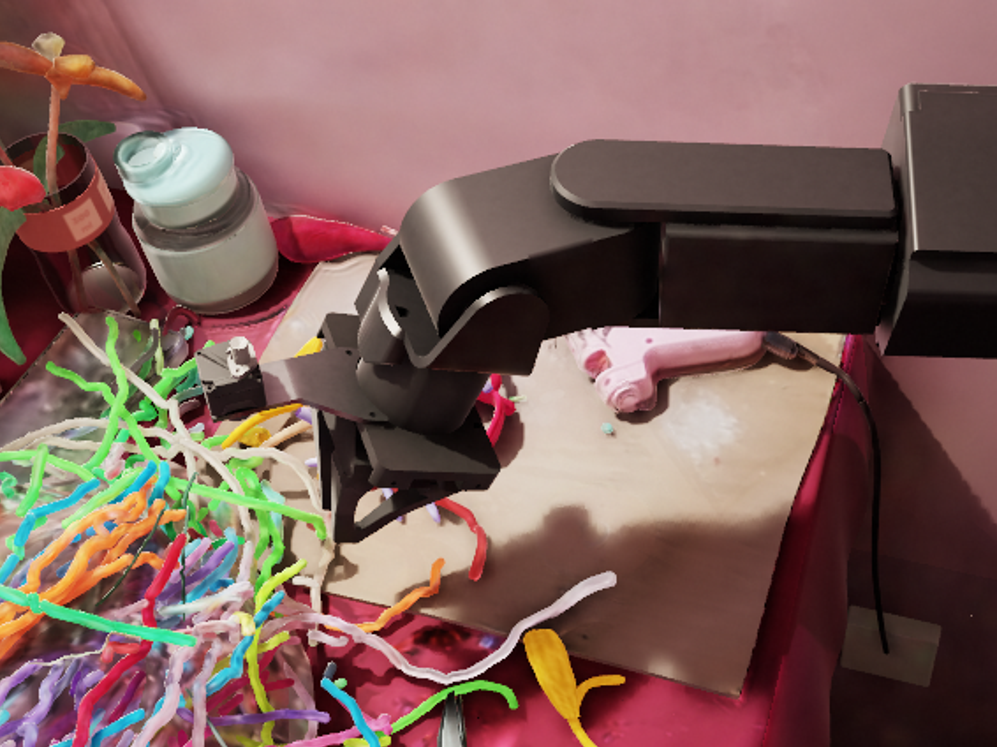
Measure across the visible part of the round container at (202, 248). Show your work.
True size ≈ 7.9 cm
Edges: (151, 267), (271, 225)
Size in the image = √((271 - 151)² + (267 - 225)²) = 127 px
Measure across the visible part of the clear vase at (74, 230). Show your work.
True size ≈ 5.7 cm
Edges: (31, 252), (116, 210)
Size in the image = √((116 - 31)² + (252 - 210)²) = 95 px
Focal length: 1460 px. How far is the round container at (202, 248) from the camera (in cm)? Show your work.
Depth = focal length · true size / size in the image = 1460 · 7.9 / 127 = 90.8 cm
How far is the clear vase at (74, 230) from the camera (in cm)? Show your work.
Depth = focal length · true size / size in the image = 1460 · 5.7 / 95 = 87.6 cm
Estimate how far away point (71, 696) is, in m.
0.680
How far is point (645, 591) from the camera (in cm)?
80.6
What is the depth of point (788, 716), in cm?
79.2
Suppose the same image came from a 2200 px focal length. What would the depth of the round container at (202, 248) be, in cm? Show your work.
Depth = focal length · true size / size in the image = 2200 · 7.9 / 127 = 136.9 cm
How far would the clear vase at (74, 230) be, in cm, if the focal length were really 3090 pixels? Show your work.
Depth = focal length · true size / size in the image = 3090 · 5.7 / 95 = 185.4 cm
